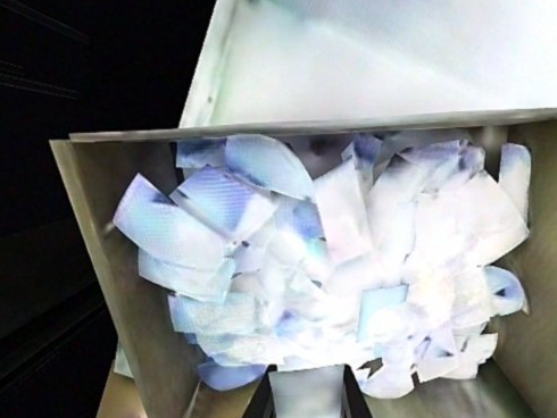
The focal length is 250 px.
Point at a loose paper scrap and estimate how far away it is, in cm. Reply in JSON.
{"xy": [438, 209], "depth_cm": 13.3}
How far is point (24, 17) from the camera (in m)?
0.761
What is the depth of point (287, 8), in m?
0.139
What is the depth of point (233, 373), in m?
0.165
